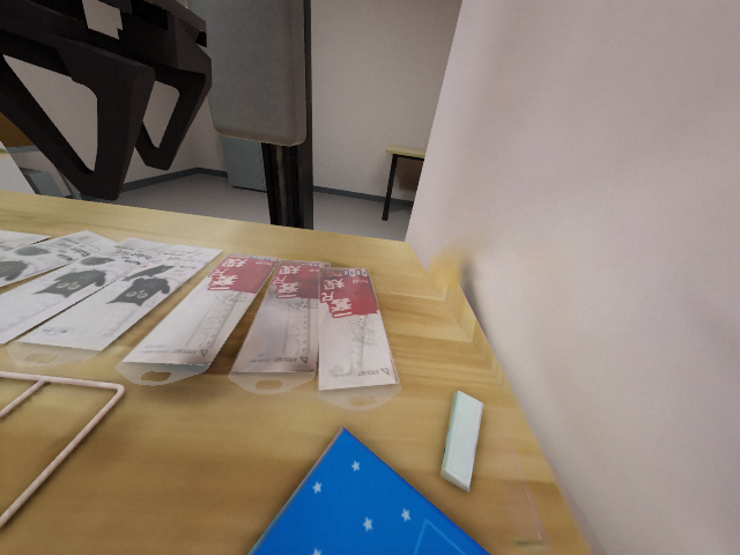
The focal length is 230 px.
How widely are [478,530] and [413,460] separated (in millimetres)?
54

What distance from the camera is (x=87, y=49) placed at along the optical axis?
0.09 meters

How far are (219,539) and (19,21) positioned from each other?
255 millimetres

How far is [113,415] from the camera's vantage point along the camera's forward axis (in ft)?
0.61

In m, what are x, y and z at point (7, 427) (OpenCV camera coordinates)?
(-0.266, 0.110, 0.171)

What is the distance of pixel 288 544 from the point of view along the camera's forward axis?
136mm

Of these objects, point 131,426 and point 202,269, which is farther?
point 202,269

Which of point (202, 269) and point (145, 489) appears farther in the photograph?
point (202, 269)

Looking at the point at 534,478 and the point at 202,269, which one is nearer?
the point at 534,478

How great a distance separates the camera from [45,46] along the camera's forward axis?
0.297 ft

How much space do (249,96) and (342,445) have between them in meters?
0.55

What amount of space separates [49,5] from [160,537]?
0.923 ft

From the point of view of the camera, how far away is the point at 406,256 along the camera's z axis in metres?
0.47

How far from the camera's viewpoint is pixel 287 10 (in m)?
0.36

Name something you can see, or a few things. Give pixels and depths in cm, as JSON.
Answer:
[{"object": "white wire rack", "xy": [44, 475], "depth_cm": 15.0}, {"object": "white owl ruler packet", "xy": [80, 276], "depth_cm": 30.0}, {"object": "mint green block", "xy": [461, 467], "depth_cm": 17.9}, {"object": "red white ruler packet", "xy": [363, 355], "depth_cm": 25.7}]

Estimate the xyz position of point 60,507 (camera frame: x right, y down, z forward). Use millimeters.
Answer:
(-190, 141, 143)

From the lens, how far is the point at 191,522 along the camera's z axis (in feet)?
0.48

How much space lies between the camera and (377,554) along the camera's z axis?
5.38 inches
